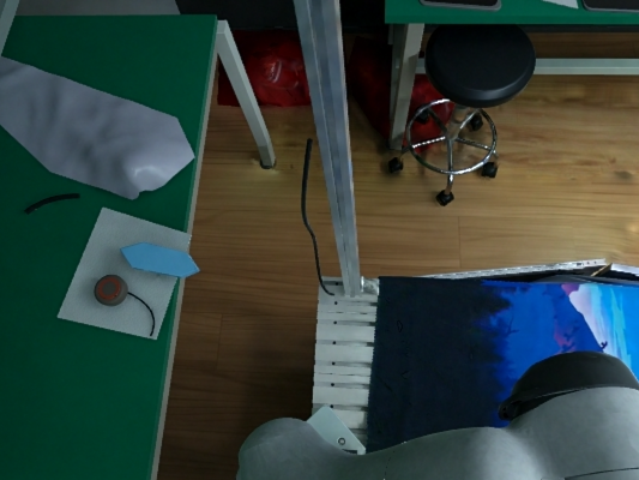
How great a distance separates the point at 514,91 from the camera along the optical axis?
1.415m

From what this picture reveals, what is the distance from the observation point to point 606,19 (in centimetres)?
125.9

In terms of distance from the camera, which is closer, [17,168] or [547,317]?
[547,317]

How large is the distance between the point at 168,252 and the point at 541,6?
103.4 centimetres

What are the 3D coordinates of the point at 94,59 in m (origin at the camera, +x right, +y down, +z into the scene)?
(-0.556, -0.445, 1.294)

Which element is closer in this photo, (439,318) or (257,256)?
(439,318)

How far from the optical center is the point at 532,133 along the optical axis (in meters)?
2.013

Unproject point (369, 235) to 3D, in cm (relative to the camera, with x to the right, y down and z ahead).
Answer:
(18.0, -1.5, 190.5)

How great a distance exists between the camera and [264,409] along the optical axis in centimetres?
171.7

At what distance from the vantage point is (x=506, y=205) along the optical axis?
1918mm

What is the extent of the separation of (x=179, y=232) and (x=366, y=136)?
43.72 inches

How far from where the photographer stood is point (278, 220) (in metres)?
1.944

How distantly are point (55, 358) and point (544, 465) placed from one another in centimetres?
94.1

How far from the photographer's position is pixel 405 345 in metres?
1.024

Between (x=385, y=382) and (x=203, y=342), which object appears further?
(x=203, y=342)

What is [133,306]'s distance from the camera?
3.509 feet

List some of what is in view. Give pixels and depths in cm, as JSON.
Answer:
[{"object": "round brown-grey disc", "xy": [116, 291], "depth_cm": 105.2}, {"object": "plastic sheet", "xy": [131, 136], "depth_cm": 117.0}]

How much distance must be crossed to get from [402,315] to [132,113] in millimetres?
759
